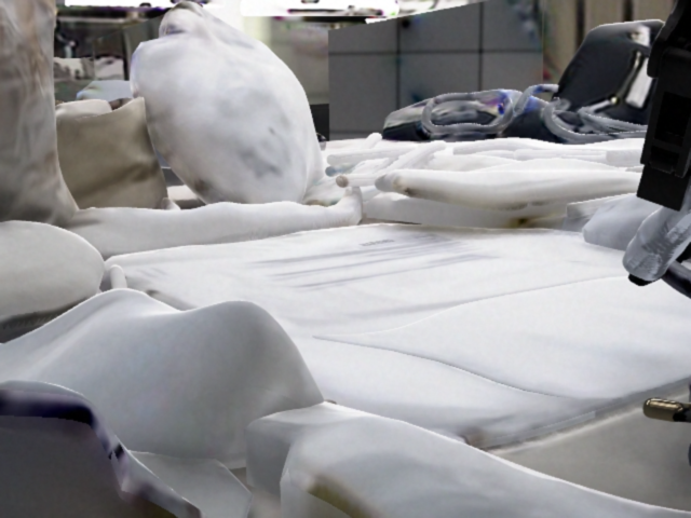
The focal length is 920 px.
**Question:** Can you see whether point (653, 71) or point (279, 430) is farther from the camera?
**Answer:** point (279, 430)

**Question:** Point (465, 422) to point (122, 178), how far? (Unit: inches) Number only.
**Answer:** 27.3

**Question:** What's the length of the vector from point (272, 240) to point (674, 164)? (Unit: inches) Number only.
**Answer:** 21.0

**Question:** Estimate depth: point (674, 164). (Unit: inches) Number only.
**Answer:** 13.5

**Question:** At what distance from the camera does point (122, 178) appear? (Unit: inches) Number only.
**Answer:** 40.8

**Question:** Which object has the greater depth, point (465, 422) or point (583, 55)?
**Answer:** point (583, 55)

